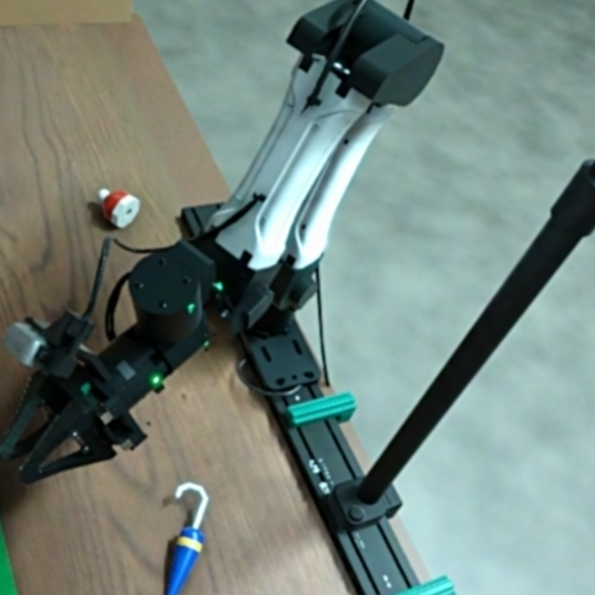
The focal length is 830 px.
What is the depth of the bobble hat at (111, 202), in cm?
100.8
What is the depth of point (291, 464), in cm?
92.0
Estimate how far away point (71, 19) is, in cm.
127.6
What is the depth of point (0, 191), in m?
1.050
